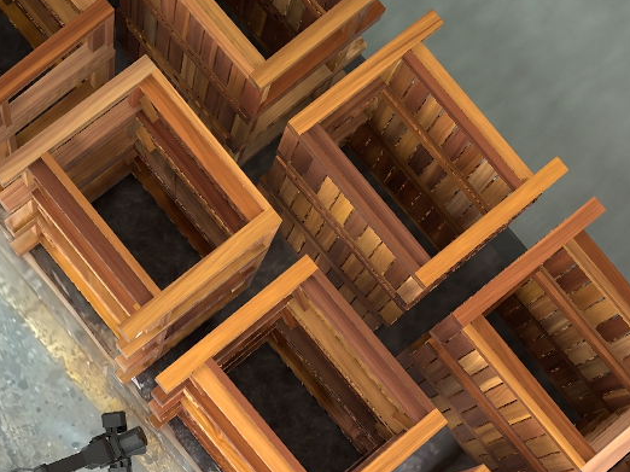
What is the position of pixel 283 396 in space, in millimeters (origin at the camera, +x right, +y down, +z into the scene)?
(-89, 447, 4906)

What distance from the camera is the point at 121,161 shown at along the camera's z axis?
4.940m

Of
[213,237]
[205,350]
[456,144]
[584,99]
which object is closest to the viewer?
[205,350]

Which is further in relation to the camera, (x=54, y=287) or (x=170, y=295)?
(x=54, y=287)

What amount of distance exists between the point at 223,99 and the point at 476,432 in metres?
1.084

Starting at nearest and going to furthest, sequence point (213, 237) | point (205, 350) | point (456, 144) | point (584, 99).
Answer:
point (205, 350)
point (456, 144)
point (213, 237)
point (584, 99)

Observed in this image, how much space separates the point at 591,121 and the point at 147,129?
1.470m

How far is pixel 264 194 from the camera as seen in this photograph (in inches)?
188.67

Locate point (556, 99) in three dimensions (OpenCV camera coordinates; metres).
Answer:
(0.709, -0.399, 5.177)

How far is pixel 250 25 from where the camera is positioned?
5055 mm

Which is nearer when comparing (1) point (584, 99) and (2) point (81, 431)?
(2) point (81, 431)

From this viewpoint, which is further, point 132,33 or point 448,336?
point 132,33

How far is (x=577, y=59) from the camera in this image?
5208 mm

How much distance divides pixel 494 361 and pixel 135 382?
1215 millimetres

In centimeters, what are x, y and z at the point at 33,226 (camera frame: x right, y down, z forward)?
(-74.4, -2.5, 465.3)

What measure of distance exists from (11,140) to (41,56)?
407 mm

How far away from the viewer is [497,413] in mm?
4330

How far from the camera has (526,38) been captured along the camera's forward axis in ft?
17.070

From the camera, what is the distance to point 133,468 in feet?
15.818

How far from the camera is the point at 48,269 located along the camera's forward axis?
489.8 centimetres

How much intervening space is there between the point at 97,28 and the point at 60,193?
414 millimetres

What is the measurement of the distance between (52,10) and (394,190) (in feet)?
3.746

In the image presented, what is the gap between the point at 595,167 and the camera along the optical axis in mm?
5150
